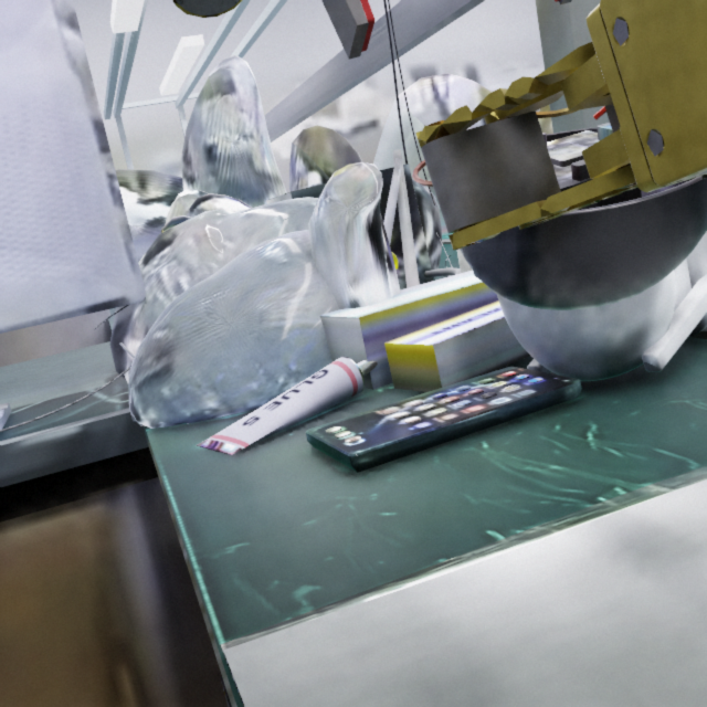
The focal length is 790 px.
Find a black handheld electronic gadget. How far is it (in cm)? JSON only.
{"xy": [457, 413], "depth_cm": 48.4}
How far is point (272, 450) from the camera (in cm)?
52.9
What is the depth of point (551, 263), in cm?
24.7
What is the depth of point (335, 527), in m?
0.382
